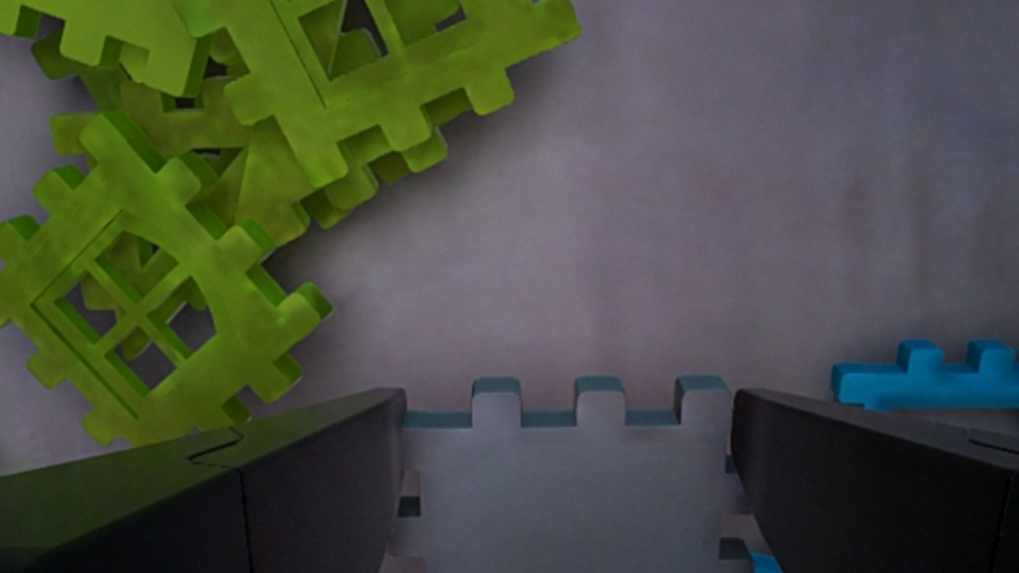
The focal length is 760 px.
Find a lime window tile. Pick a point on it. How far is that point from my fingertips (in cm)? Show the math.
Where the fingertips would meet: pixel (583, 412), depth ≈ 11.0 cm
Lime window tile: pixel (75, 356), depth ≈ 13.6 cm
Forward = object depth − fingertip depth = 13.6 − 11.0 = 2.6 cm
Right of the fingertips ≈ -8.9 cm
Down from the fingertips ≈ -0.4 cm
Total distance = √(forward² + right² + down²) = √(2.6² + (-8.9)² + (-0.4)²) = 9.3 cm
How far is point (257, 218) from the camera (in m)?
0.128
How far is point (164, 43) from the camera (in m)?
0.118
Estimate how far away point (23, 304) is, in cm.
13.5
